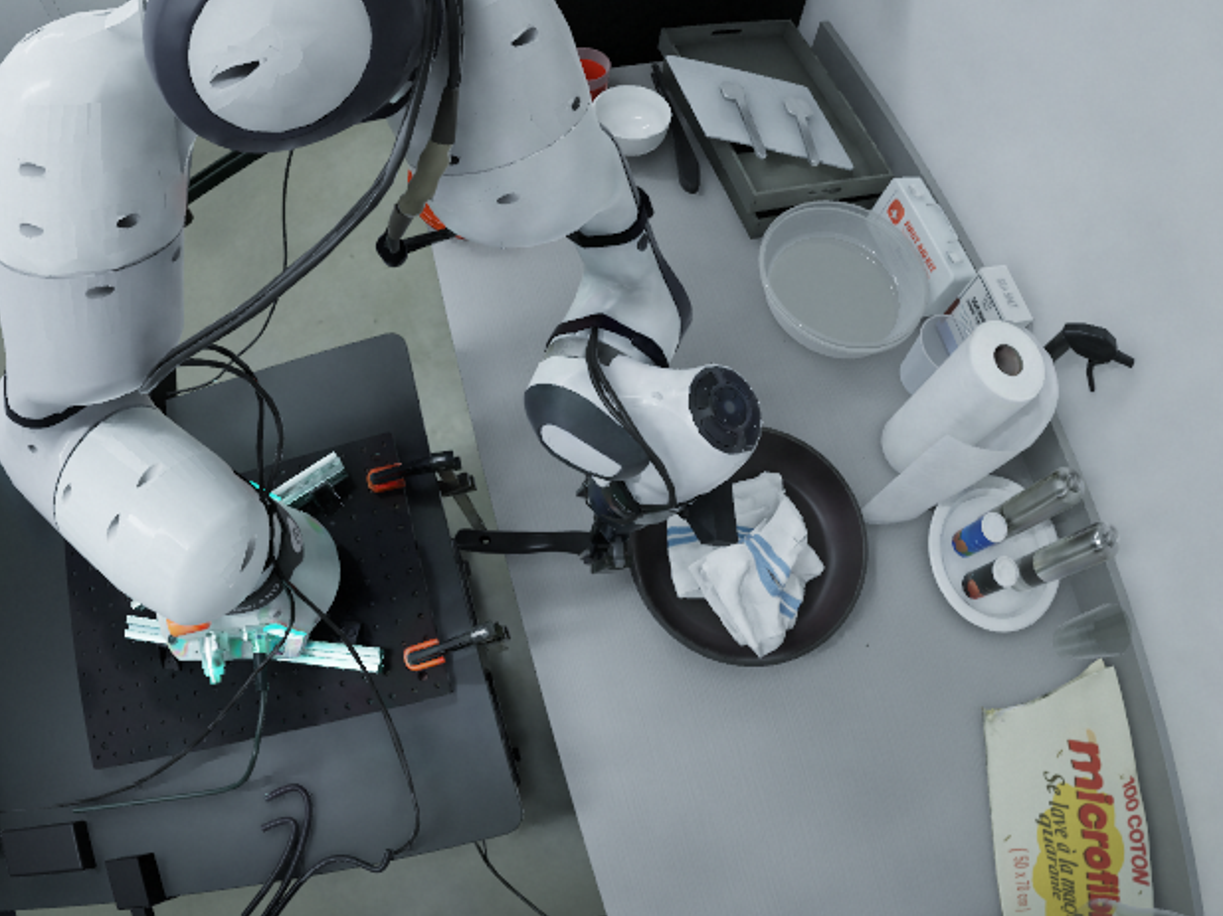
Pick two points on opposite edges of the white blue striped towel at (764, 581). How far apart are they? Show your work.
Physical size ≈ 14.1 cm
Edges: (720, 617), (809, 547)
Size in pixels = √((809 − 720)² + (617 − 547)²) = 113 px
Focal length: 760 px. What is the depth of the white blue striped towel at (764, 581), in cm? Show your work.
Depth = focal length × physical size / size in pixels = 760 × 14.1 / 113 = 94.8 cm
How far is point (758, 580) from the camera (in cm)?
87.3
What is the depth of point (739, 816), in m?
0.89
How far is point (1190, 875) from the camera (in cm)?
76.5
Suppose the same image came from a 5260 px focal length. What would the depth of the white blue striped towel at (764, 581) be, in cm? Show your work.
Depth = focal length × physical size / size in pixels = 5260 × 14.1 / 113 = 656.3 cm
